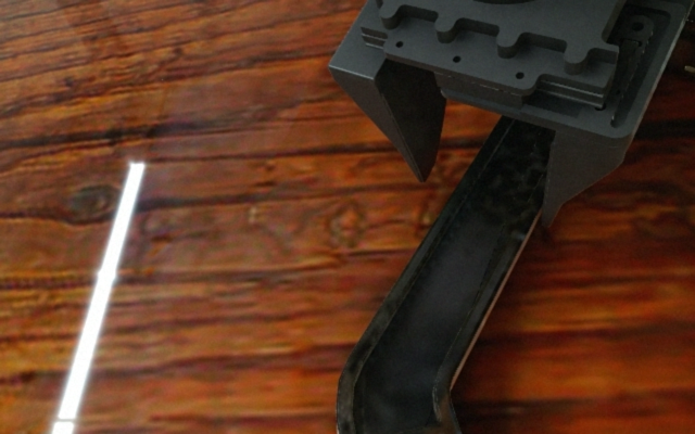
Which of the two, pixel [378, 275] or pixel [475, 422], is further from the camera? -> The more distant is pixel [378, 275].
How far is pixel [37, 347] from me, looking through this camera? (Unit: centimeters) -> 28.0 cm, roughly.
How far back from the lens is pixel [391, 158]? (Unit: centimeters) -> Roughly 30.4 cm.
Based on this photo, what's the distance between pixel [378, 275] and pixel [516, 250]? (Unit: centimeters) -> ~6.3 cm
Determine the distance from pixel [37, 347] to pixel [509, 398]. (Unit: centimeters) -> It's about 21.0 cm.
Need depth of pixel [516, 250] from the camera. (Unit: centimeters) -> It's 23.6 cm away.
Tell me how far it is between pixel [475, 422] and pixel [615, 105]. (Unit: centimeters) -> About 12.3 cm apart.
